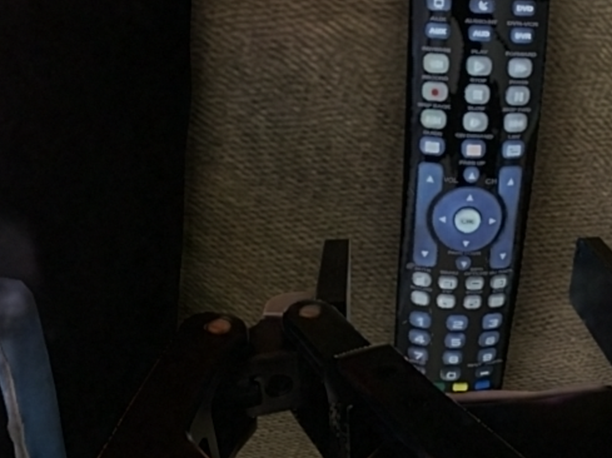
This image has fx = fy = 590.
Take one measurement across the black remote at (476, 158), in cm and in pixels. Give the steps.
True size ≈ 4.8 cm
Edge pixels: (403, 155), (535, 161)
Size in pixels = √((535 - 403)² + (161 - 155)²) = 132 px
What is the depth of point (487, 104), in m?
0.194
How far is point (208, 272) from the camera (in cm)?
24.9
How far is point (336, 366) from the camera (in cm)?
9.4
